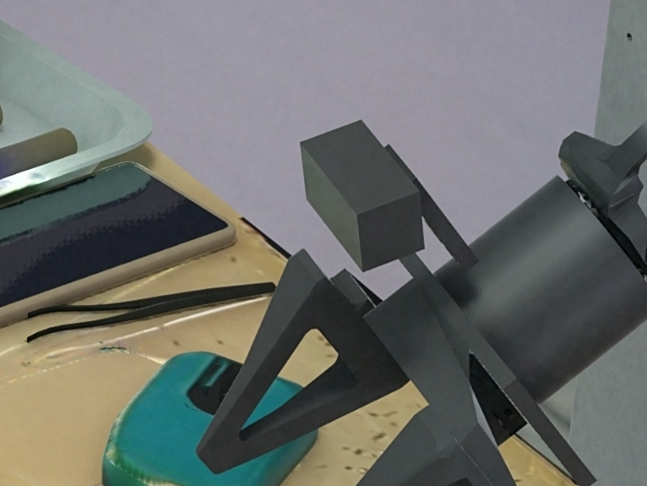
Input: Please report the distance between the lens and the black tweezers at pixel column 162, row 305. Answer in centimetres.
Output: 156
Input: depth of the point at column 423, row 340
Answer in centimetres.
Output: 119
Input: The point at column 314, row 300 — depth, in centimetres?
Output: 122
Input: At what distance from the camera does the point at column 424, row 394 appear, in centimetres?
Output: 117
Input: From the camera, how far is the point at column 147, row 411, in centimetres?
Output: 146
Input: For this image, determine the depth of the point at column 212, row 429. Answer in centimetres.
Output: 124
